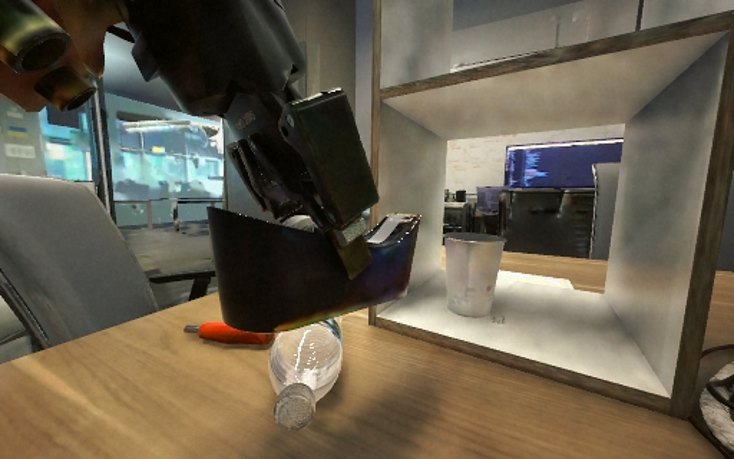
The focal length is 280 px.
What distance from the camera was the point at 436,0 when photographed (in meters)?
0.483

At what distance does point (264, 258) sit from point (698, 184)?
0.330 metres

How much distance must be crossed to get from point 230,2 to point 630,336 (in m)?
0.490

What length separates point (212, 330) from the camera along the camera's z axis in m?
0.335

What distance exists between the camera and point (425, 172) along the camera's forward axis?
1.634 feet

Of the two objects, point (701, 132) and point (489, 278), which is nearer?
point (701, 132)

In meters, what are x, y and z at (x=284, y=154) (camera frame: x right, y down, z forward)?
(-0.044, -0.041, 0.149)

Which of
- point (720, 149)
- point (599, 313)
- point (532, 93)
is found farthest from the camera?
point (599, 313)

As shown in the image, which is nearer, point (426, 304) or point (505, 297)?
point (426, 304)

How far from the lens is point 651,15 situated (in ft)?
1.195

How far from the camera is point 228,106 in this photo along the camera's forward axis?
16.2cm

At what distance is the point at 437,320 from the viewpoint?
37.2 cm

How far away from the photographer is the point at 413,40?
0.416 m

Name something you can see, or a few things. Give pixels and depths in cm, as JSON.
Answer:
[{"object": "black tape dispenser", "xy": [254, 290], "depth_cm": 15.1}, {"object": "looped black cords", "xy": [710, 386], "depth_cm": 22.8}, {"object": "white cup", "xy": [482, 253], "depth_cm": 35.8}]

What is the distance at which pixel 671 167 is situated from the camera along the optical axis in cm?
26.9

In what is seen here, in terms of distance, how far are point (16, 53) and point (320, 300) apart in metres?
0.154

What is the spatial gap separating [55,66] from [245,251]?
0.395ft

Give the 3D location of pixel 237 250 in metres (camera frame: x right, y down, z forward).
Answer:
(-0.069, 0.011, 0.147)
